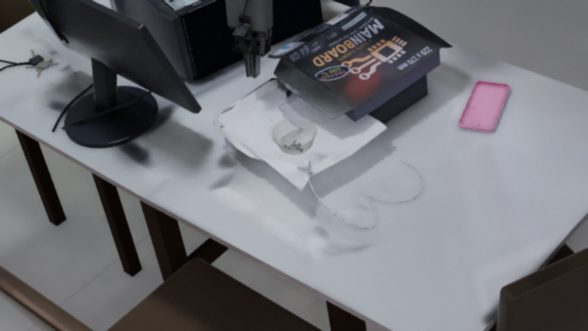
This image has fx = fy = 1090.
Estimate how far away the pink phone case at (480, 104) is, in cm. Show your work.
True span ≈ 8.2 cm
Edges: (467, 99), (500, 112)
Apparent span = √((500 - 467)² + (112 - 99)²) = 35 px
Distance = focal length · true span / apparent span = 1090 · 8.2 / 35 = 255.4 cm
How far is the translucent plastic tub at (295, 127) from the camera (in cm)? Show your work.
True span ≈ 9.3 cm
Edges: (271, 136), (315, 136)
Apparent span = 315 - 271 = 44 px
Distance = focal length · true span / apparent span = 1090 · 9.3 / 44 = 230.4 cm
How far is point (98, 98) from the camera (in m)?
2.475
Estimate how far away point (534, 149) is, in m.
2.249
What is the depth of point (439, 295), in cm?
198.2
